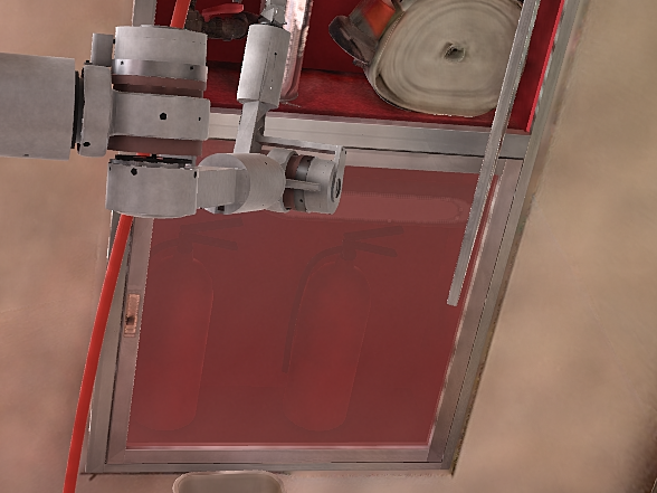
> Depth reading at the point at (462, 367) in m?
2.35 m
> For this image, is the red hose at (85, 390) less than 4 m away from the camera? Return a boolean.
true
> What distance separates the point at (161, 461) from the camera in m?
2.31 m
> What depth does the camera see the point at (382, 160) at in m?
2.08 m
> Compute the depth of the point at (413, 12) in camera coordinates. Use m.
2.02 m
